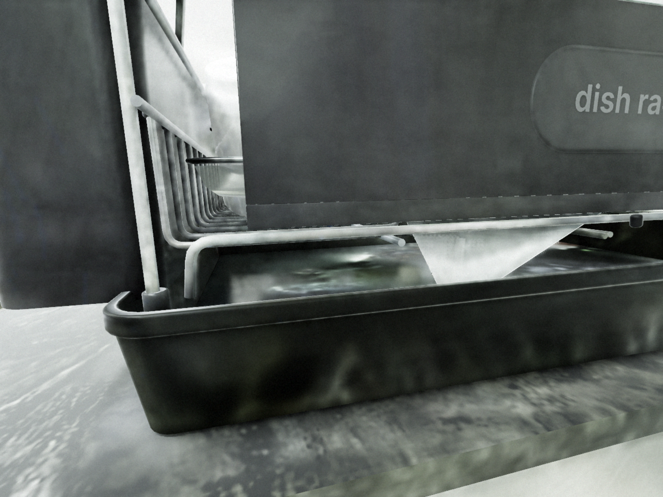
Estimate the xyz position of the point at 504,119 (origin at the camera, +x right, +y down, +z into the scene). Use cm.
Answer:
(6.7, -5.0, 12.7)

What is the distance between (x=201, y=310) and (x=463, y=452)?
95 mm

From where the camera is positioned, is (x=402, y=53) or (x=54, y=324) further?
(x=54, y=324)

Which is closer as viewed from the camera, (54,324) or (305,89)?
(305,89)

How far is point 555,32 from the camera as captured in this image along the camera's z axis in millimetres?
125

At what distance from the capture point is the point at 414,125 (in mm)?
119

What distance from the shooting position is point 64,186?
4.31 inches

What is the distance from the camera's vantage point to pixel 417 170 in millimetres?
122

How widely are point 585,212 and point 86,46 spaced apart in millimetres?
199

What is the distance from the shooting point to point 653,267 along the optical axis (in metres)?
0.143

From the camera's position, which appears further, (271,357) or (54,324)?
(54,324)

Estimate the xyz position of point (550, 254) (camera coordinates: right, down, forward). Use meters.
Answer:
(0.219, 0.006, 0.326)

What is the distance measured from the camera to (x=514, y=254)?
142 mm

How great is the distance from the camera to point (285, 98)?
10.7 centimetres

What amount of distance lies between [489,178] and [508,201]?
0.52 inches

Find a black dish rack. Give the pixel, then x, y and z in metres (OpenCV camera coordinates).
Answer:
(228,342), at (-0.034, 0.031, 0.108)

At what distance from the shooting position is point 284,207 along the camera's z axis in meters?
0.113

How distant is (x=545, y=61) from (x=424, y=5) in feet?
0.177
